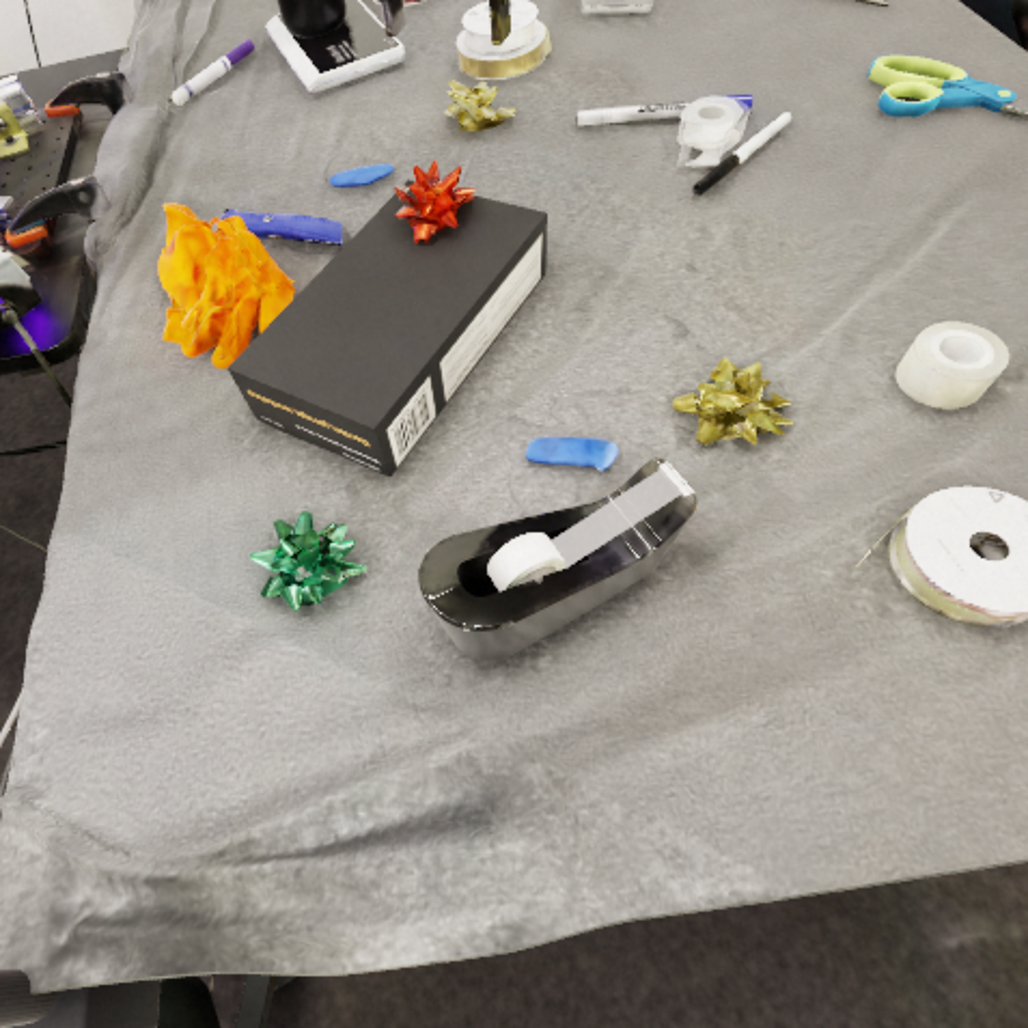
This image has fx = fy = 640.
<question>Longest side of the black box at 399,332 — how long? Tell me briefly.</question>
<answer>Estimated 24.8 cm.</answer>
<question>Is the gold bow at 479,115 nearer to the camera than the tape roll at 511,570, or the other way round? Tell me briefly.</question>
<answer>Should be the tape roll.</answer>
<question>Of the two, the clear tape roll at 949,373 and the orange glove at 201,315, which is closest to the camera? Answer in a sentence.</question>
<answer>The nearer one is the clear tape roll.</answer>
